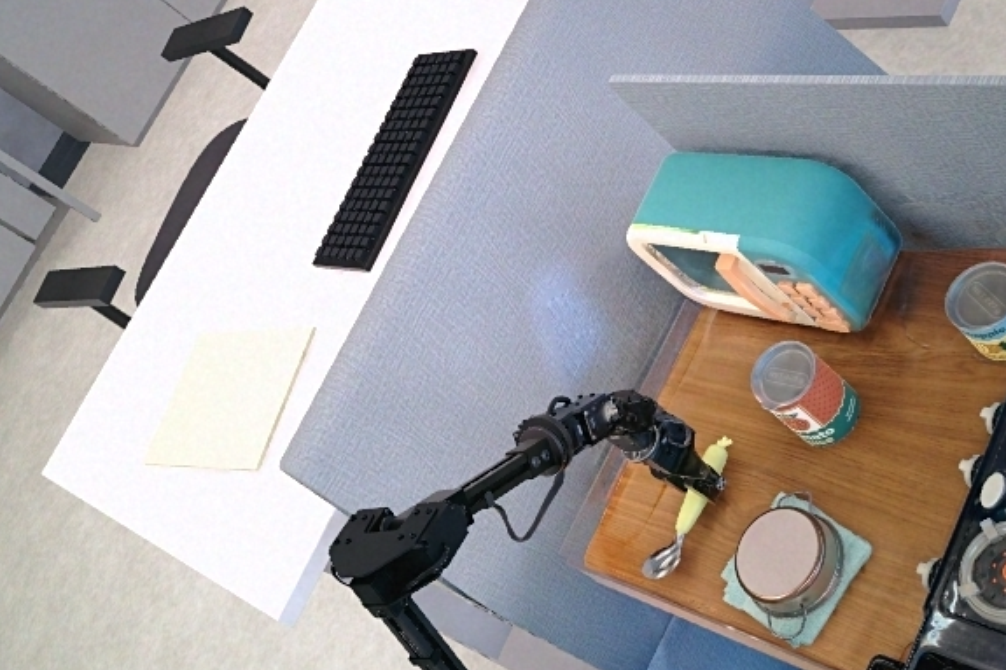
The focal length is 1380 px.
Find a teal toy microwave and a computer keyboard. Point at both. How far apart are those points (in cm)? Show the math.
Teal toy microwave: at (744, 226), depth ≈ 124.7 cm
Computer keyboard: at (394, 163), depth ≈ 192.3 cm
Offset across the image ≈ 37.3 cm
Depth offset = 192.3 - 124.7 = 67.6 cm
Distance = √(offset across the image² + depth offset²) = √(37.3² + 67.6²) = 77.2 cm
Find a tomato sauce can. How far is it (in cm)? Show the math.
Position in the image: (807, 408)
Opposite edges: (761, 355), (848, 434)
Apparent size = √((848 - 761)² + (434 - 355)²) = 118 px
Physical size ≈ 10.5 cm
Depth = focal length · physical size / apparent size = 1380 · 10.5 / 118 = 122.8 cm
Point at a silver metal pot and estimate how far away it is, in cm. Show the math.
Position in the image: (795, 551)
Opposite edges: (757, 517), (822, 605)
Apparent size = √((822 - 757)² + (605 - 517)²) = 109 px
Physical size ≈ 9.4 cm
Depth = focal length · physical size / apparent size = 1380 · 9.4 / 109 = 119.0 cm
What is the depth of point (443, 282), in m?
1.55
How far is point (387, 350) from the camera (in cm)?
153.1
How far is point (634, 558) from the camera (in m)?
1.34
